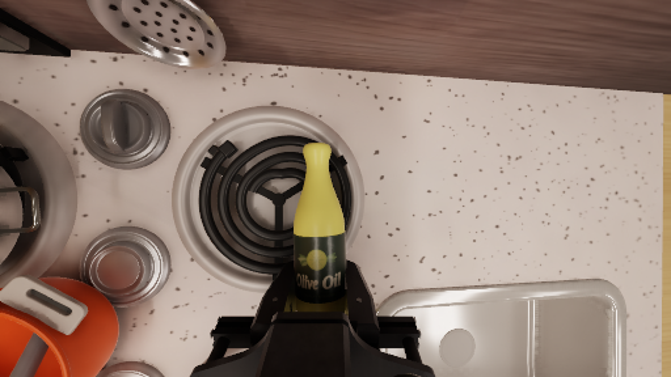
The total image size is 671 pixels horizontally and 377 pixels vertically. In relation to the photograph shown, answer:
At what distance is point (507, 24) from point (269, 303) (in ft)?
0.658

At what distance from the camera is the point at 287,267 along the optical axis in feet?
0.475

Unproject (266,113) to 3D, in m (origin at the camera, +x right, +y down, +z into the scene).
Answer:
(-0.049, -0.054, 0.165)

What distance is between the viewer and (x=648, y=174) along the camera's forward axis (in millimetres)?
223

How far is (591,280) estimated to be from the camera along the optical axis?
21.1 cm

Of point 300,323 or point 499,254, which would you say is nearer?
point 300,323

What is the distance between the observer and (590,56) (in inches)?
6.43

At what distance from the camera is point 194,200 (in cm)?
16.4

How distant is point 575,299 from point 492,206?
0.158m

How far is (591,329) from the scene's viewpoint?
0.230 meters

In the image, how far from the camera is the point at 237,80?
0.172 meters

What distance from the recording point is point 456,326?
0.878 ft

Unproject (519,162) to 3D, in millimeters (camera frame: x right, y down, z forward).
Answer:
(162, -23, 204)

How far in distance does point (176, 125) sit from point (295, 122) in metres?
0.085

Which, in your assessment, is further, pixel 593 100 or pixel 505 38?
pixel 593 100

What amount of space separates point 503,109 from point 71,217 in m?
0.339

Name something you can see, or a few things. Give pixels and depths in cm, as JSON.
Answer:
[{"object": "yellow bottle", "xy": [324, 236], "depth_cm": 13.2}, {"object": "knob", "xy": [139, 125], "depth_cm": 15.5}]

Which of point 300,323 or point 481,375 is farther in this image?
point 481,375
